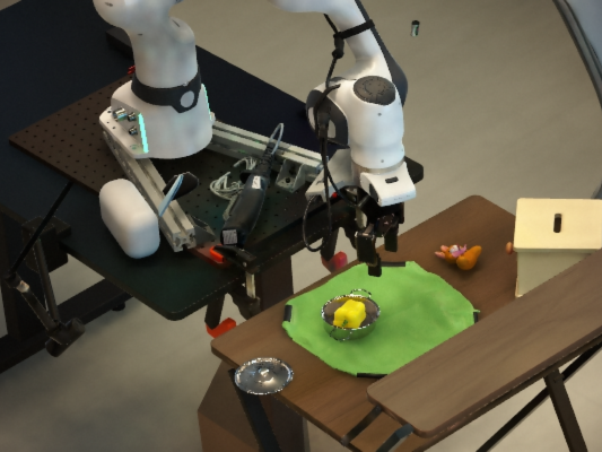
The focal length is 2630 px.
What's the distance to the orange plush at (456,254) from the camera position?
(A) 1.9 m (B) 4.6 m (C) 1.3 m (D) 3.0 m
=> B
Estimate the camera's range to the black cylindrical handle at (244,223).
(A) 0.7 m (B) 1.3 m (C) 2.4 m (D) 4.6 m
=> D
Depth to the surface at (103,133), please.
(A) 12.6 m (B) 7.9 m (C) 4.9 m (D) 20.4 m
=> C
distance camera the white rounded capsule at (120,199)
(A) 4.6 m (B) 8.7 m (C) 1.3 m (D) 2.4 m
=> A
